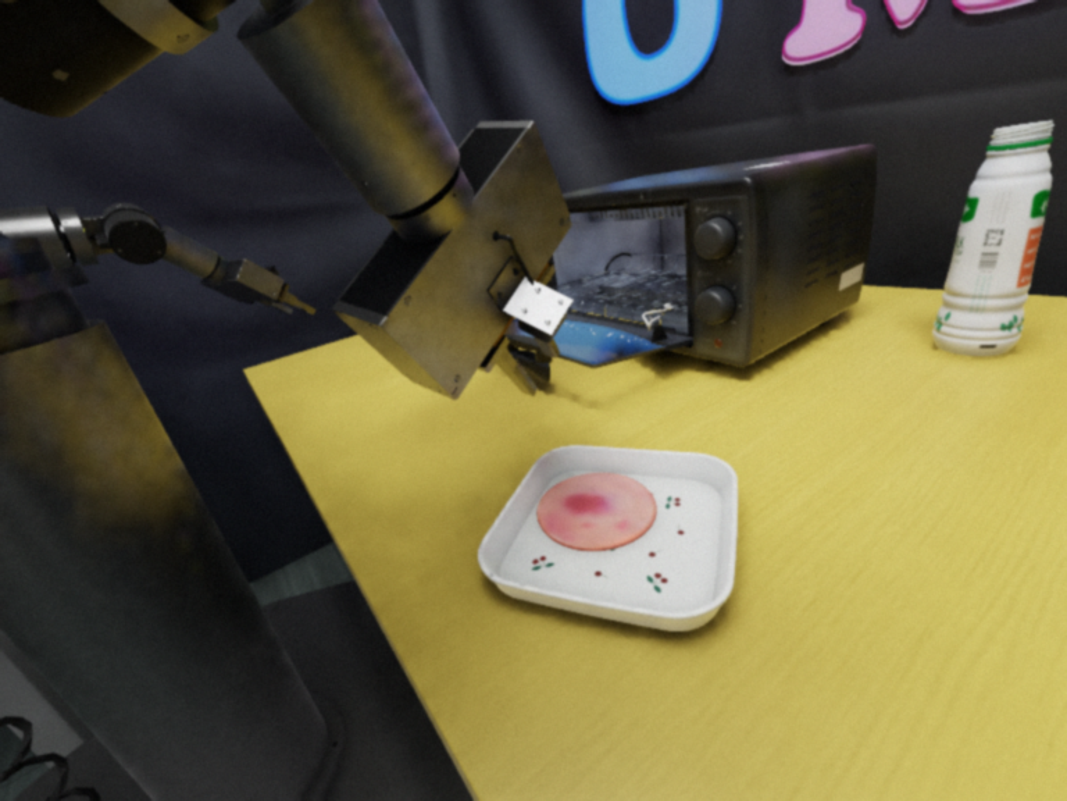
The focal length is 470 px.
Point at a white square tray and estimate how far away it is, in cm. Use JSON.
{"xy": [521, 563], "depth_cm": 30.0}
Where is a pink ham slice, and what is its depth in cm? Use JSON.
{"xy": [585, 506], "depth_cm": 33.6}
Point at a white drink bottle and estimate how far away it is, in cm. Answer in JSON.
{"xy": [1005, 278], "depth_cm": 42.1}
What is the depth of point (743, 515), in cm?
31.2
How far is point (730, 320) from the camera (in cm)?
47.1
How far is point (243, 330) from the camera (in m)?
1.277
